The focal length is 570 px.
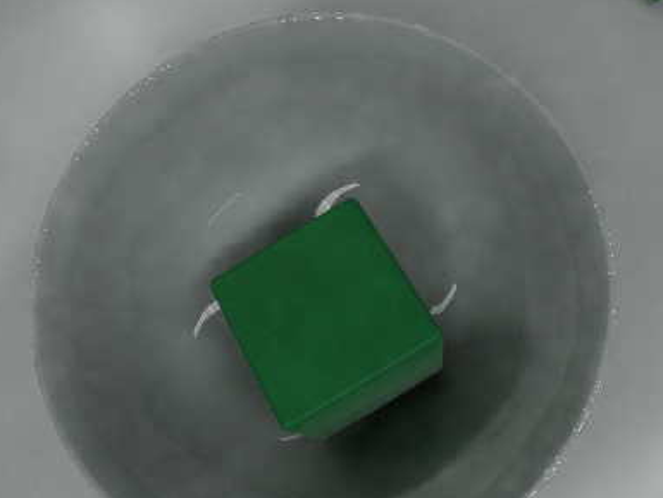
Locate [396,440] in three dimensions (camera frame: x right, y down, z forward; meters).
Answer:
(0.021, 0.063, 0.178)

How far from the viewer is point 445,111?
166mm

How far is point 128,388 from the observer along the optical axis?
16.6cm

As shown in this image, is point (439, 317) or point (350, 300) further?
point (439, 317)

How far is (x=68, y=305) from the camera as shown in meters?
0.15

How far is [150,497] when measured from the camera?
0.429 ft

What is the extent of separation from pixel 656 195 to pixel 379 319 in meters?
0.14

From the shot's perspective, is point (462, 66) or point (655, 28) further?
point (655, 28)

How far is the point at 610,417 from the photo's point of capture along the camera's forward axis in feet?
0.61

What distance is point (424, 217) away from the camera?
0.20 m

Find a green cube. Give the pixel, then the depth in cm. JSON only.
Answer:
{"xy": [298, 304], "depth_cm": 15.2}

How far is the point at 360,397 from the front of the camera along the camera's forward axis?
0.15m

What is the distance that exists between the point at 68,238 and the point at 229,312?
5.3 centimetres

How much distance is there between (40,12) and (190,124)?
19.0 centimetres

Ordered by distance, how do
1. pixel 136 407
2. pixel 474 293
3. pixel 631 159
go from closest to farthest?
pixel 136 407 < pixel 474 293 < pixel 631 159

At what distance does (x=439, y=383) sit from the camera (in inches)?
7.26

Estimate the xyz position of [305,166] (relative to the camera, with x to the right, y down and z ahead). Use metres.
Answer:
(-0.010, -0.030, 0.205)

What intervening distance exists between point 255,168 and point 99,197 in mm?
61
